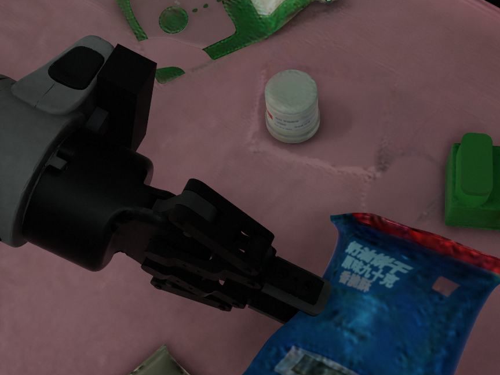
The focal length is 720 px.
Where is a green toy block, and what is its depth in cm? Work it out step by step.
Location: (470, 193)
Edges: (482, 228), (483, 133)
Apparent span = √((483 − 482)² + (228 − 133)²) = 95 px
Actual span ≈ 8.6 cm
Distance = focal length × actual span ÷ apparent span = 720 × 8.6 ÷ 95 = 65.2 cm
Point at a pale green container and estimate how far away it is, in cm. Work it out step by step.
Location: (279, 126)
Edges: (266, 122), (319, 118)
Apparent span = √((319 − 266)² + (122 − 118)²) = 53 px
Actual span ≈ 5.2 cm
Distance = focal length × actual span ÷ apparent span = 720 × 5.2 ÷ 53 = 70.6 cm
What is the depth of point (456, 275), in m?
0.432
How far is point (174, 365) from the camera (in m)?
0.576
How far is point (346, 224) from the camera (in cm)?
45.6
